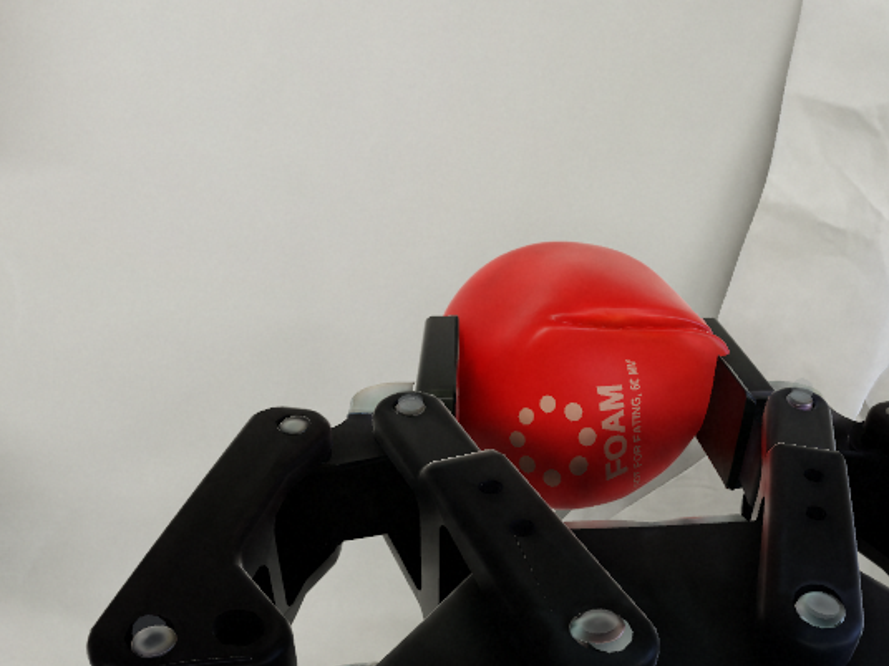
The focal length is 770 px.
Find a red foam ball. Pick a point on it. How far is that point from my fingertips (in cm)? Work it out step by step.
Where the fingertips would meet: at (568, 346), depth ≈ 17.3 cm
Red foam ball: at (644, 361), depth ≈ 14.7 cm
Ahead = object depth - fingertip depth = 14.7 - 17.3 = -2.6 cm
Right of the fingertips ≈ 1.1 cm
Down from the fingertips ≈ 0.3 cm
Distance = √(ahead² + right² + down²) = √((-2.6)² + 1.1² + 0.3²) = 2.8 cm
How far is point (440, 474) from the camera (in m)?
0.099
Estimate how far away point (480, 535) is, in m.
0.089
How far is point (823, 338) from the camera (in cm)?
23.7
